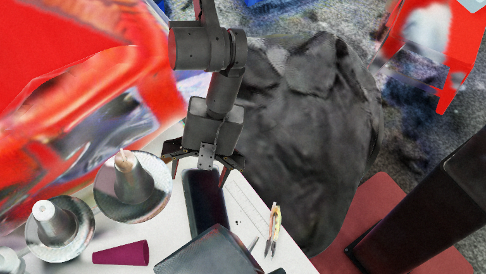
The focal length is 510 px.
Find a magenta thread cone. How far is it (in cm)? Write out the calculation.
Location: (130, 250)
Endpoints: (93, 252), (149, 252)
Size in the image = 149 - 93 = 56 px
Real size ≈ 10.4 cm
Distance from the camera = focal length * real size / size in the image = 510 * 10.4 / 56 = 94.7 cm
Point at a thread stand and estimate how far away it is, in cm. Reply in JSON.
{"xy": [103, 179], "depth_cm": 84.3}
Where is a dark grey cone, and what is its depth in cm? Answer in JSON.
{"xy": [57, 234], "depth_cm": 75.5}
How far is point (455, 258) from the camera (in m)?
1.779
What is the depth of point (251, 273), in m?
0.751
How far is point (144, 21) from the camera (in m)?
0.867
